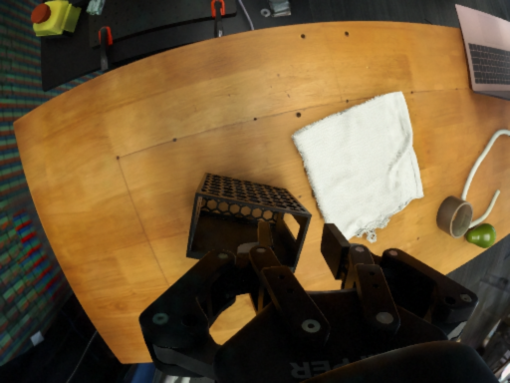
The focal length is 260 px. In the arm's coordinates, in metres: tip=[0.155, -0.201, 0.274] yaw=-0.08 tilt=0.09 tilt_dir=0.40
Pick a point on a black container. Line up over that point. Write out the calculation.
Black container: at (206, 237)
Spot straight below the gripper: (255, 173)
Gap right in the image ≈ -0.072 m
Gap up in the image ≈ -0.071 m
Image right, in the arm's axes = (cos(yaw), sin(yaw)) = (cos(-0.08), sin(-0.08)) = (0.997, -0.080)
Image up, in the arm's axes = (-sin(yaw), cos(yaw)) = (0.080, 0.997)
Move = gap right × image right + gap up × image up = -0.072 × (0.997, -0.080) + (-0.071) × (0.080, 0.997) = (-0.077, -0.065) m
Goal = tip + move = (0.155, -0.201) + (-0.077, -0.065) = (0.078, -0.266) m
Distance to move = √((-0.077)² + (-0.065)²) = 0.101 m
Lined up before the move (within 0.02 m)? 0.101 ≥ 0.02, so no
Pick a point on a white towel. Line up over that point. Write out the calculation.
White towel: at (346, 150)
Spot straight below the gripper: (255, 173)
Gap right in the image ≈ 0.146 m
Gap up in the image ≈ 0.045 m
Image right, in the arm's axes = (cos(yaw), sin(yaw)) = (cos(-0.08), sin(-0.08)) = (0.997, -0.080)
Image up, in the arm's axes = (-sin(yaw), cos(yaw)) = (0.080, 0.997)
Move = gap right × image right + gap up × image up = 0.146 × (0.997, -0.080) + 0.045 × (0.080, 0.997) = (0.149, 0.033) m
Goal = tip + move = (0.155, -0.201) + (0.149, 0.033) = (0.304, -0.168) m
Distance to move = √(0.149² + 0.033²) = 0.153 m
Lined up before the move (within 0.02 m)? 0.153 ≥ 0.02, so no
